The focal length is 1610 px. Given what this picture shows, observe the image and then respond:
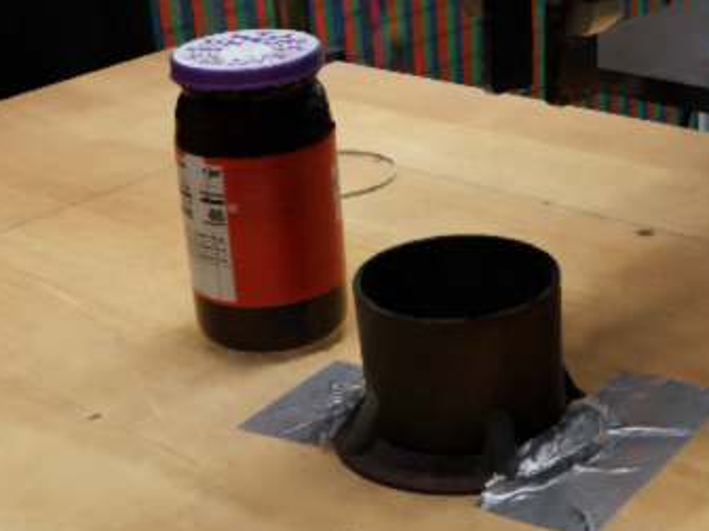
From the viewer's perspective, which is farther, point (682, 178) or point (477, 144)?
point (477, 144)

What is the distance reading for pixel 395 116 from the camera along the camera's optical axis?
1.030m

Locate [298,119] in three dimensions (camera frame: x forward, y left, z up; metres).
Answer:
(0.679, 0.023, 0.061)

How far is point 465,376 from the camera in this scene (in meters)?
0.588

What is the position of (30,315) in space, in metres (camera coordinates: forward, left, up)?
(0.781, 0.158, -0.024)

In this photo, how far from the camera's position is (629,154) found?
0.927 m

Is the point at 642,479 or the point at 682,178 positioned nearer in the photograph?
the point at 642,479

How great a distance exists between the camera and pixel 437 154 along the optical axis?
0.954m

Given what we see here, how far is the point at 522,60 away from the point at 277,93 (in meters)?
0.125

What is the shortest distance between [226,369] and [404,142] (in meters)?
0.312

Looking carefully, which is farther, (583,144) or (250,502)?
(583,144)

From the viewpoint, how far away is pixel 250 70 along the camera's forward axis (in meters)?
0.664

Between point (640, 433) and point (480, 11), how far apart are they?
6.86 inches

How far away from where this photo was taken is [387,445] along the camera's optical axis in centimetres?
61.6

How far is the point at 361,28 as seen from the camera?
1727mm

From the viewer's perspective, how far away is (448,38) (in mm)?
1827

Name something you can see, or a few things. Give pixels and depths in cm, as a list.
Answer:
- black jar holder [480,388]: 59.1 cm
- short silver tape [319,411]: 66.2 cm

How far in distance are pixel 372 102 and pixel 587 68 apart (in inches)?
19.58
